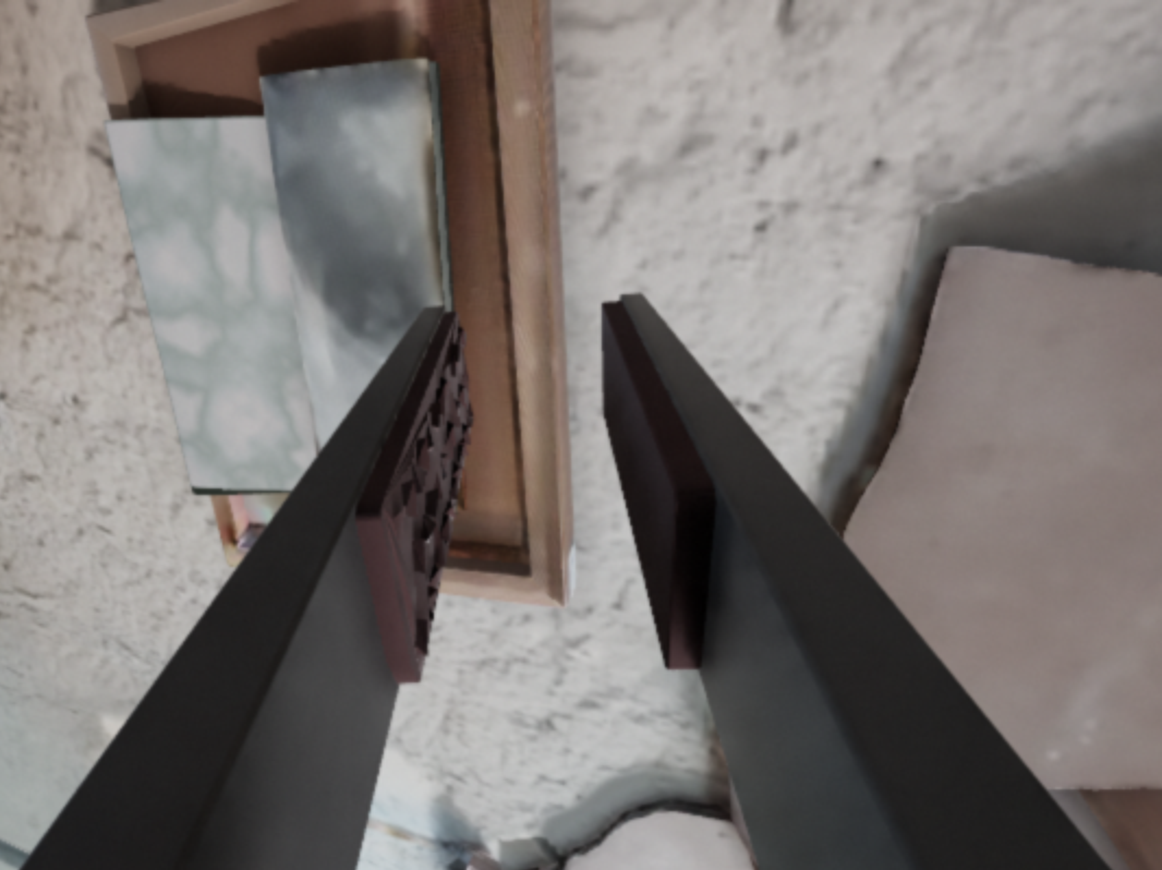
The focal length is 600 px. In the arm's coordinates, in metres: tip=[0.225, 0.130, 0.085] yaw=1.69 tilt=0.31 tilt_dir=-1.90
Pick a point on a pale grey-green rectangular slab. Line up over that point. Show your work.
Pale grey-green rectangular slab: at (201, 227)
Going straight down, the gripper lands at: (614, 294)
Offset right in the picture ≈ -0.121 m
Offset up in the picture ≈ 0.026 m
Picture right, in the arm's axes = (cos(yaw), sin(yaw)) = (cos(1.69), sin(1.69)) = (-0.119, 0.993)
Picture up, in the arm's axes = (-sin(yaw), cos(yaw)) = (-0.993, -0.119)
Move = offset right * picture right + offset up * picture up = -0.121 * (-0.119, 0.993) + 0.026 * (-0.993, -0.119) = (-0.011, -0.123) m
New position = tip + move = (0.225, 0.130) + (-0.011, -0.123) = (0.214, 0.007) m
Length of the move = sqrt((-0.011)^2 + (-0.123)^2) = 0.123 m
Lined up already (within 0.02 m)? 0.123 >= 0.02, so no
